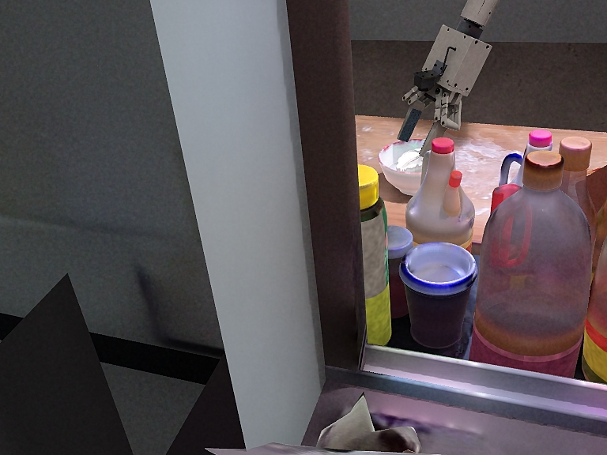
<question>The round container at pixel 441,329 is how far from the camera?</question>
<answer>~81.5 centimeters</answer>
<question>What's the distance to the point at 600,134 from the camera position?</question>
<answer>~120.7 centimeters</answer>
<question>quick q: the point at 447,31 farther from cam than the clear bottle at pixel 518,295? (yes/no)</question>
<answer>yes</answer>
